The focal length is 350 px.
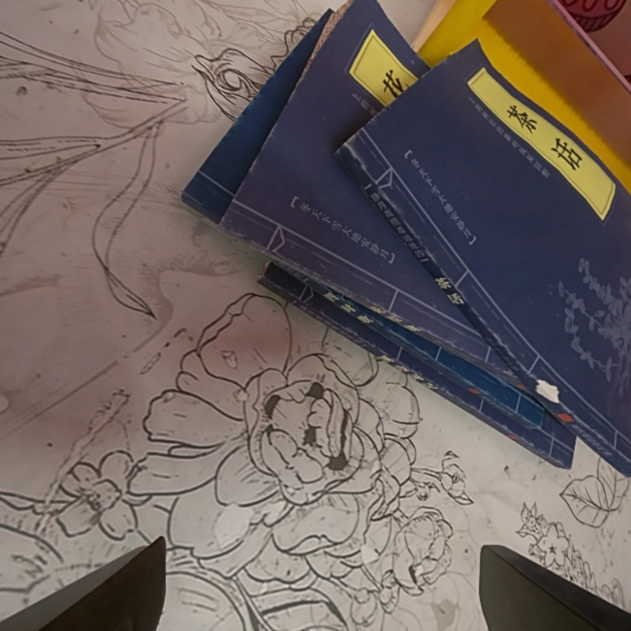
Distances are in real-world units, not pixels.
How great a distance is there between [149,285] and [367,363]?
9.3 cm

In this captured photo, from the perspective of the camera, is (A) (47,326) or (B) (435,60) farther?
(B) (435,60)

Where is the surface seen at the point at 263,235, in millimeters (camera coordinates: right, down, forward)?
(-18, -27, 118)

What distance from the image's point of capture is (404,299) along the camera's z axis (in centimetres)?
13.4

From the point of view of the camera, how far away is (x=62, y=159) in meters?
0.121

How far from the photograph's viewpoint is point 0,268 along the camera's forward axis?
10.8 cm

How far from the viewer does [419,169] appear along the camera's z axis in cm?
12.9

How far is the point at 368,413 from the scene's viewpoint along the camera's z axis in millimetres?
150

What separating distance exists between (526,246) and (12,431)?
0.629 ft

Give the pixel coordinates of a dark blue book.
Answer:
[516,255]

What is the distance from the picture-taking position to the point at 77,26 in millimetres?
132

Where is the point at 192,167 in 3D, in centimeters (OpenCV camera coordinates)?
(-5.0, -6.0, 13.9)

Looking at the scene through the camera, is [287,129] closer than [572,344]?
Yes

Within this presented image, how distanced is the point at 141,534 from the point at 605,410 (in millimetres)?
186

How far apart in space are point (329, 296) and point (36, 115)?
121mm

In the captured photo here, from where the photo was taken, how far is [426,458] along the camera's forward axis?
0.157 metres

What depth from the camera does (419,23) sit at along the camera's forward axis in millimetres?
220

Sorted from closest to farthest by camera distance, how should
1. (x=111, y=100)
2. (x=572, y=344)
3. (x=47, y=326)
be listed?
1. (x=47, y=326)
2. (x=111, y=100)
3. (x=572, y=344)
